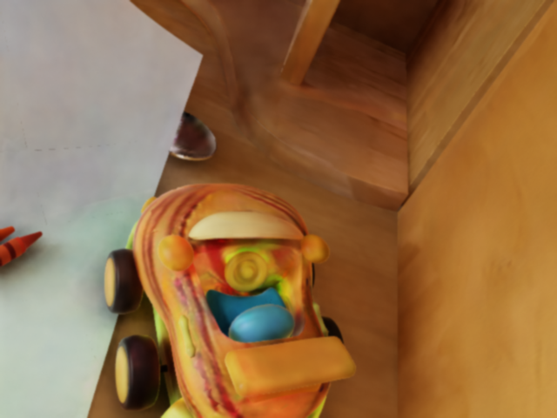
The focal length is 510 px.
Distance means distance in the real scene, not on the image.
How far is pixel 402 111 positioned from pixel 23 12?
0.28 m

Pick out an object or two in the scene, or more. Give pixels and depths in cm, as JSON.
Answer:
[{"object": "orange toy car", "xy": [251, 249], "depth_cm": 21.2}, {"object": "red crayon", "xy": [11, 248], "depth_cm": 21.9}]

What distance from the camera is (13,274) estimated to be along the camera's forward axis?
22.4 centimetres

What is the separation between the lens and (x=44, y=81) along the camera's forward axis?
258 mm

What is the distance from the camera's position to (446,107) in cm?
34.0

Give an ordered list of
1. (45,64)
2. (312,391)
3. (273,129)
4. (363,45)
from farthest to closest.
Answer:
(363,45) → (273,129) → (45,64) → (312,391)

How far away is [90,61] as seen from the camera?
0.893 feet

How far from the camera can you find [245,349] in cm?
17.5

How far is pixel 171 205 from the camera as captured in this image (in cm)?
21.4

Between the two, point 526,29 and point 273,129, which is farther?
point 273,129

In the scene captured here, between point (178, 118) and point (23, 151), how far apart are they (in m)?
0.09

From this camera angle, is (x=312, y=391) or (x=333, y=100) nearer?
(x=312, y=391)

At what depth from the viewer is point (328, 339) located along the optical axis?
0.19 metres

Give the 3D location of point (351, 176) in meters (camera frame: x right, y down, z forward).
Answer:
(0.047, -0.021, 0.331)

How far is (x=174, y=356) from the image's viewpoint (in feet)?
0.63

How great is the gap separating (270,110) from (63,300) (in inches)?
7.33

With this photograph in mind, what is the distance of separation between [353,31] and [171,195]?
33.1cm

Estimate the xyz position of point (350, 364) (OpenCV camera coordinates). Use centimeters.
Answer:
(2.6, 5.5, 18.3)
